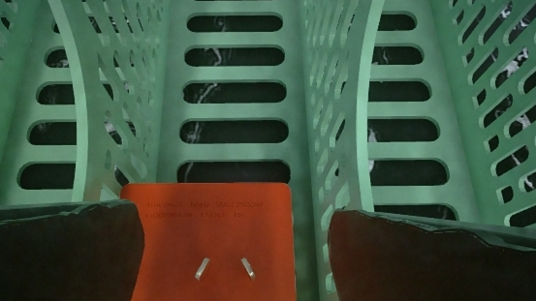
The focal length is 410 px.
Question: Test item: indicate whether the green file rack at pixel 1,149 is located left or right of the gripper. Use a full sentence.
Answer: To grasp the green file rack at pixel 1,149, the jaws have to slide left.

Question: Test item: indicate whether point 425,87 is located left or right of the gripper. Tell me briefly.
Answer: To grasp point 425,87, the jaws have to slide right.

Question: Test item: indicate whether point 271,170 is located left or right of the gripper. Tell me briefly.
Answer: To grasp point 271,170, the jaws have to slide right.

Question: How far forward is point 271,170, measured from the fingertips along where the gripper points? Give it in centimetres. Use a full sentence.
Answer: In the pointing direction, the distance still to close between the jaws and point 271,170 is 10.5 cm.

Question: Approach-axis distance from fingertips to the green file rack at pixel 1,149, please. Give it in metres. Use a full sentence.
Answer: Along the tool axis, the green file rack at pixel 1,149 sits beyond the tool tip by 0.109 m.

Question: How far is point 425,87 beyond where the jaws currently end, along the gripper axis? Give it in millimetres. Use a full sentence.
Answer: Along the gripper's pointing direction, point 425,87 lies ahead of the fingertips by 148 mm.

